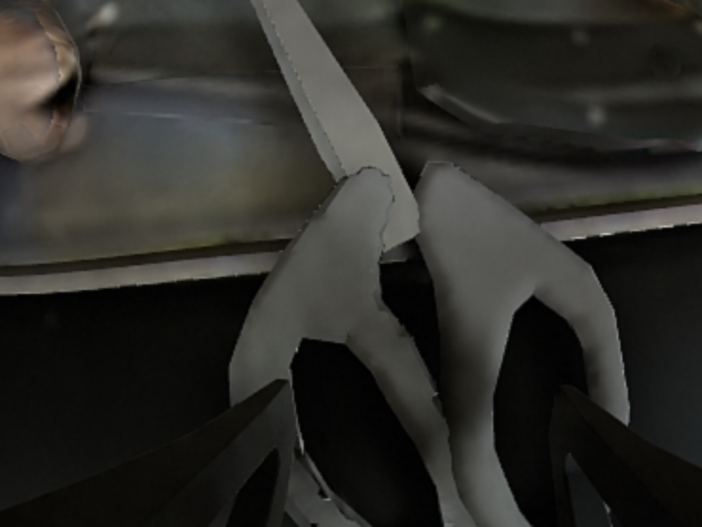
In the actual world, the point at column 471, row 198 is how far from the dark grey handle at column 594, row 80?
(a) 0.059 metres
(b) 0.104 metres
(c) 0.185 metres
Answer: (a)
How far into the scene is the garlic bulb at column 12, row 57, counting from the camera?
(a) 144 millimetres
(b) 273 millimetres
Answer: (a)
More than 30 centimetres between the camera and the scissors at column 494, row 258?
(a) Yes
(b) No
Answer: (b)
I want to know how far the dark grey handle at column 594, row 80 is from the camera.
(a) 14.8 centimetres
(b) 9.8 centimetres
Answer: (a)
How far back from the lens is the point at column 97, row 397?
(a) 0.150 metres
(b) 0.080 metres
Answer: (a)
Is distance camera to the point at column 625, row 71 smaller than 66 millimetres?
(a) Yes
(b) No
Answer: (b)
